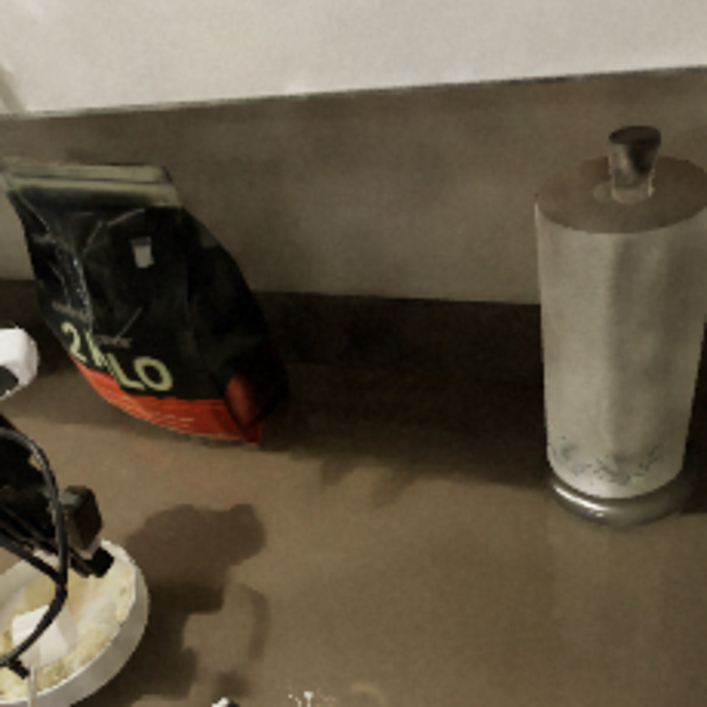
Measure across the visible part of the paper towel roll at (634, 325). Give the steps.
Actual size ≈ 12.3 cm
Edges: (541, 325), (703, 325)
Size in pixels = 703 - 541 = 162 px
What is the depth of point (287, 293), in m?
0.846
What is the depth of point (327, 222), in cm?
75.2
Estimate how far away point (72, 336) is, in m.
0.797
